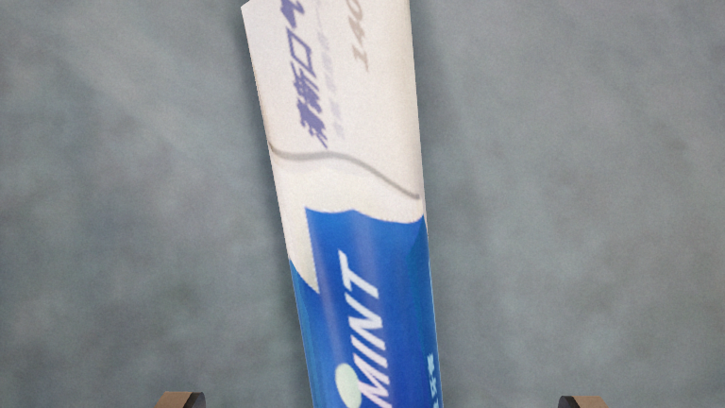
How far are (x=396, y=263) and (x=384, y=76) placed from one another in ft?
0.163

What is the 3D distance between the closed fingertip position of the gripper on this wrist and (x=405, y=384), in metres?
0.061

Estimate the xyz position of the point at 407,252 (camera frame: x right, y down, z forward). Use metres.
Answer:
(0.012, 0.013, 0.213)

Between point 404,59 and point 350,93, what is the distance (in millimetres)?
19

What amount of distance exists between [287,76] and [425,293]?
0.068m

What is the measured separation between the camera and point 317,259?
210mm

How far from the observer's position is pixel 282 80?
0.210 metres

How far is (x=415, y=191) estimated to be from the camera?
0.217 metres

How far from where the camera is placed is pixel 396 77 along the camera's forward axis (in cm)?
21.5

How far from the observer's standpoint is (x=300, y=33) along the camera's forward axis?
21.1 cm

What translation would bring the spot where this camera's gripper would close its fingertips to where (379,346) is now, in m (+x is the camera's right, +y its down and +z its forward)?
(0.001, -0.008, 0.058)

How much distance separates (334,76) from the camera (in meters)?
0.210

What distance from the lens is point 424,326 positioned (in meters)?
0.216

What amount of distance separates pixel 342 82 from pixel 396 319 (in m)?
0.064

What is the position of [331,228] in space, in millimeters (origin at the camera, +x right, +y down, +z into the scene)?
(-8, 6, 208)

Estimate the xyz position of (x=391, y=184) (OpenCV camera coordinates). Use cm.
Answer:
(0.8, -0.5, 21.2)

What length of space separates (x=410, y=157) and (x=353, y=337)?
0.050 m

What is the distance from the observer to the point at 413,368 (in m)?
0.212

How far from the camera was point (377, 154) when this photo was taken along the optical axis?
211 mm

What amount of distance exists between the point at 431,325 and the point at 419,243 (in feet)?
0.076
